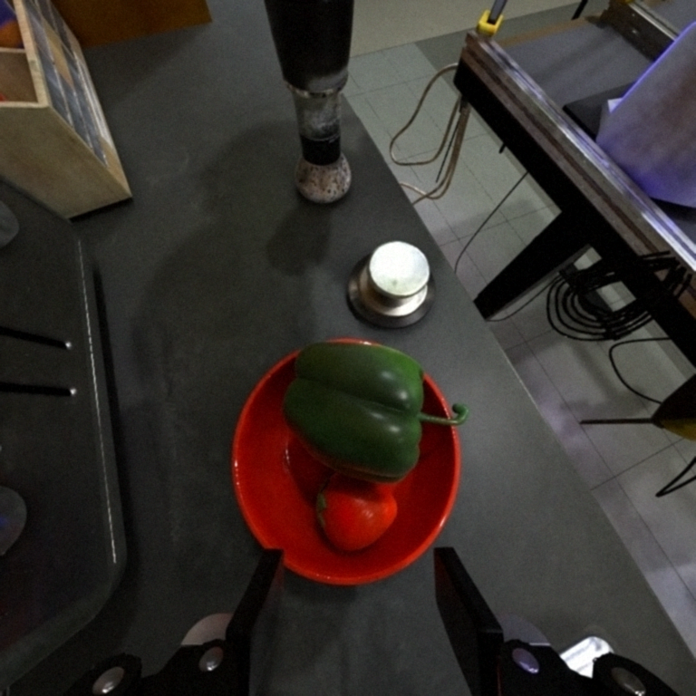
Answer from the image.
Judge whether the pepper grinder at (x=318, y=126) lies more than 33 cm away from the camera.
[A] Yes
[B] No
B

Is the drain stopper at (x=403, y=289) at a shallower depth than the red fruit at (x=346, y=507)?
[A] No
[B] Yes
A

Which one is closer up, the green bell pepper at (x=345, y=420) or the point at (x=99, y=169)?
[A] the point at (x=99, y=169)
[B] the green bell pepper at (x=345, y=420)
B

